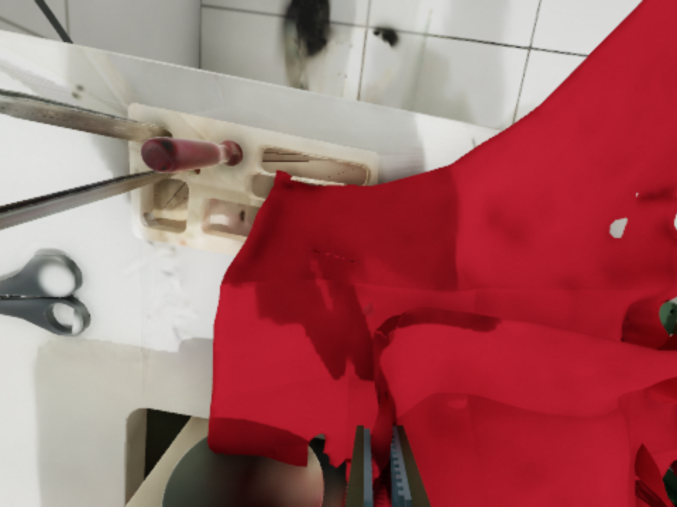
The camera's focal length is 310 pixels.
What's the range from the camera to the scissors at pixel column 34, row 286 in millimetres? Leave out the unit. 209
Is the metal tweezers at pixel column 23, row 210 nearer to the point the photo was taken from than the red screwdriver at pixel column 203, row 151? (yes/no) yes
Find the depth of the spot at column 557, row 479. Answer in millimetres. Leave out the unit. 141
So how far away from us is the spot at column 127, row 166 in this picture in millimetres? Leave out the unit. 192
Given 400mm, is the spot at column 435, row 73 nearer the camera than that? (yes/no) no
